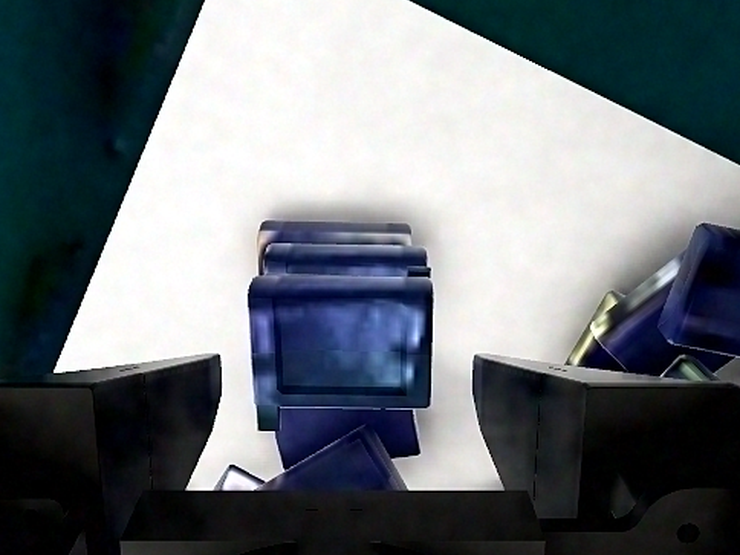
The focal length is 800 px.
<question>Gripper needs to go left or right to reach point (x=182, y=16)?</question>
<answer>left</answer>
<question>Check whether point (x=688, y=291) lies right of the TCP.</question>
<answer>yes</answer>
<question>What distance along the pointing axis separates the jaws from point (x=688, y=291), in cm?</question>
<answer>2.1 cm</answer>
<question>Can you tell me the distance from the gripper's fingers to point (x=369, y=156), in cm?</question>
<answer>7.3 cm</answer>
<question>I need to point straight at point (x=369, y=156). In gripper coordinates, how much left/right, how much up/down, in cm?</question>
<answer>right by 0.6 cm / up by 4.3 cm</answer>
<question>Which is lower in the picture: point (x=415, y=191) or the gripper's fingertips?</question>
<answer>the gripper's fingertips</answer>
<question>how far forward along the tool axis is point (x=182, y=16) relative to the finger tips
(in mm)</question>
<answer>59 mm</answer>
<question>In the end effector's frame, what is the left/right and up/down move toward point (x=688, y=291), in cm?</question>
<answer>right by 9.2 cm / up by 1.3 cm</answer>
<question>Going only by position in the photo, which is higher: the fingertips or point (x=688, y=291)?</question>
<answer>point (x=688, y=291)</answer>
